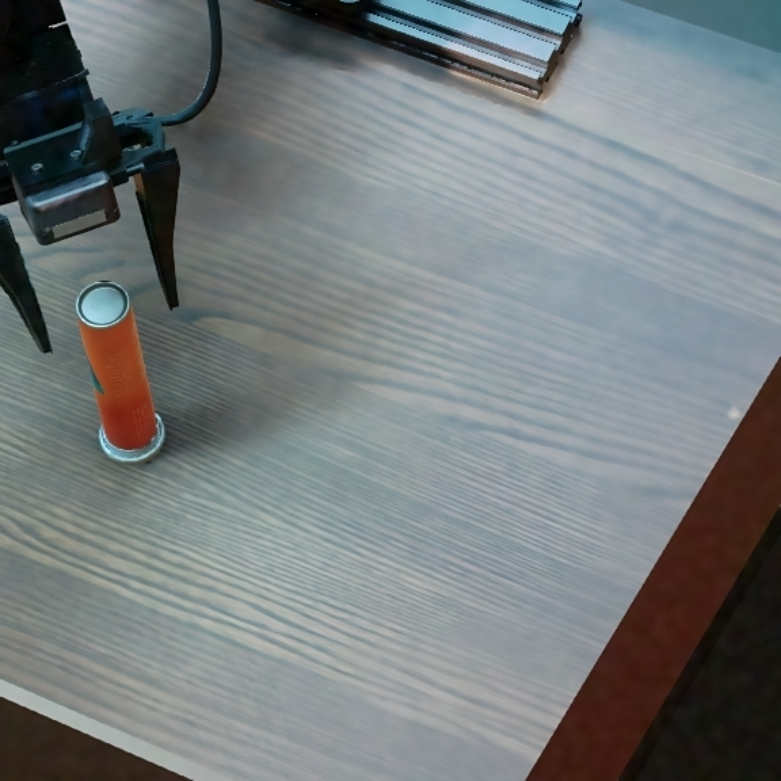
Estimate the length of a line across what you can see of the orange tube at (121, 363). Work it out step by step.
Real span ≈ 2.8 cm
Edge pixels: (89, 371), (143, 359)
Apparent span = √((143 − 89)² + (371 − 359)²) = 55 px
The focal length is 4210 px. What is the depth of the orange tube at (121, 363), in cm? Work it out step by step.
Distance = focal length × real span ÷ apparent span = 4210 × 2.8 ÷ 55 = 214.3 cm
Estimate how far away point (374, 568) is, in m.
2.17
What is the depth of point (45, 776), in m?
1.30
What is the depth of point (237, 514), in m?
2.19
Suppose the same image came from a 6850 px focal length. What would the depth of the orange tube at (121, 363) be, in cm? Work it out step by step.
Distance = focal length × real span ÷ apparent span = 6850 × 2.8 ÷ 55 = 348.7 cm
